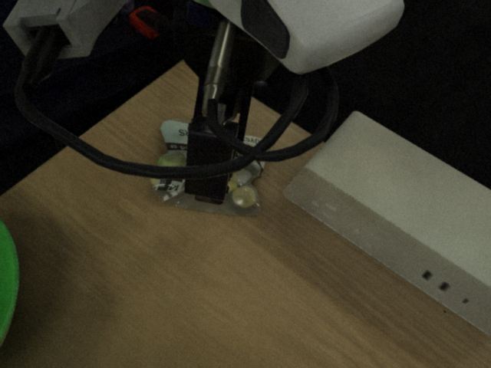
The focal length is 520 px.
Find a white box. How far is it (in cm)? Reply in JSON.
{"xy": [384, 215], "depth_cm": 36.9}
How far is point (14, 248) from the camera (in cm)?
31.7
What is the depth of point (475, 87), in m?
1.62
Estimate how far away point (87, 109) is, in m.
0.51
